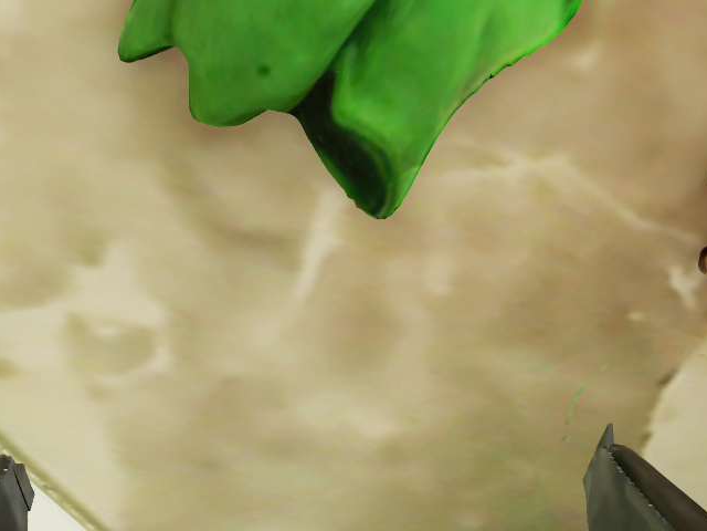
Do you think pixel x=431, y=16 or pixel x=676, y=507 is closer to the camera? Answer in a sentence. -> I'd say pixel x=676, y=507.
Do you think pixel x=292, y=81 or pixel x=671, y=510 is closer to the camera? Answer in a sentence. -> I'd say pixel x=671, y=510.
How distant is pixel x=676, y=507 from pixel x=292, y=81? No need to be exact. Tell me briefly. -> Roughly 17 cm.
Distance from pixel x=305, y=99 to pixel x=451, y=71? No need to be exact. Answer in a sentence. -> That's roughly 5 cm.
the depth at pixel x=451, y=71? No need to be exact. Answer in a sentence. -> Its depth is about 21 cm.
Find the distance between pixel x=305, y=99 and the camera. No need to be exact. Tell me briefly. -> 23 cm, roughly.
